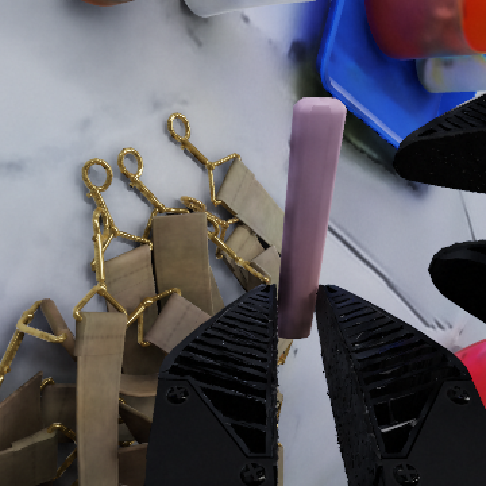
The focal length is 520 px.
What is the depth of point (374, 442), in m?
0.101
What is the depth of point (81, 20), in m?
0.273
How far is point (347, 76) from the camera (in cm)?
45.8
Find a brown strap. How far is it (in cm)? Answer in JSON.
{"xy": [99, 335], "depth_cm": 26.6}
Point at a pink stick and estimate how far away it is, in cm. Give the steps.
Location: (313, 191)
Endpoints: (285, 215), (329, 220)
Apparent span = sqrt((329 - 285)^2 + (220 - 215)^2) = 44 px
Physical span ≈ 1.2 cm
Depth = focal length * physical span / apparent span = 520 * 1.2 / 44 = 14.2 cm
